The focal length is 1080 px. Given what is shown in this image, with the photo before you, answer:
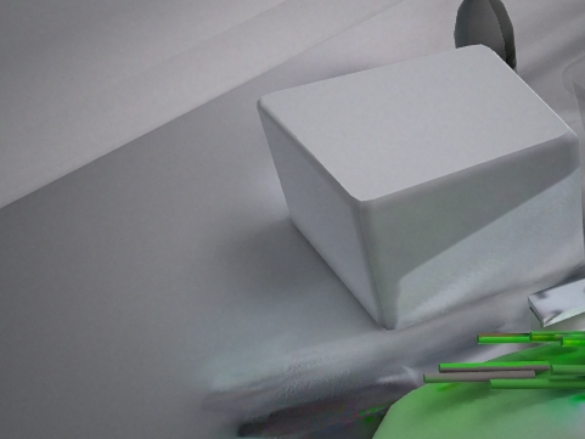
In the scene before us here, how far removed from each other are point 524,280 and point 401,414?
0.765ft

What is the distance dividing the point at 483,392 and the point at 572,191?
242 millimetres

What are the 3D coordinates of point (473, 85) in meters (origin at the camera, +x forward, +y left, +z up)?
(1.214, -0.204, 0.151)

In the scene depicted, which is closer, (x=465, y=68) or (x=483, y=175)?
(x=483, y=175)

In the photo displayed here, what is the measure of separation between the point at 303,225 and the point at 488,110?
30.5cm

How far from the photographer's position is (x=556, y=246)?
122.3 cm

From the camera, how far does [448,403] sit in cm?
112.3

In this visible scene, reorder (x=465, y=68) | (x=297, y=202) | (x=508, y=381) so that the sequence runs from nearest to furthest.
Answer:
1. (x=508, y=381)
2. (x=465, y=68)
3. (x=297, y=202)

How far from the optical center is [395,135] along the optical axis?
3.880 feet

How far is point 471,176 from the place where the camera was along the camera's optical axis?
3.685 feet

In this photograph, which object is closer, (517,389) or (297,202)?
(517,389)

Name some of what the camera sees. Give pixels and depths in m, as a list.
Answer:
- flat silvery-white rectangle (578, 304): 1.144 m
- white box (416, 172): 1.133 m

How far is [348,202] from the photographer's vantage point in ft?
3.721

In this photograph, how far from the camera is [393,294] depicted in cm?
121.0

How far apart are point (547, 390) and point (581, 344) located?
5.9 centimetres

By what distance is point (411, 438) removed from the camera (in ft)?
3.625

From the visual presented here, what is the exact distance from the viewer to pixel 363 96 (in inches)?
48.97

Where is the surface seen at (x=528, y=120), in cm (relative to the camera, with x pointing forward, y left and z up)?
(115.2, -25.3, 10.6)
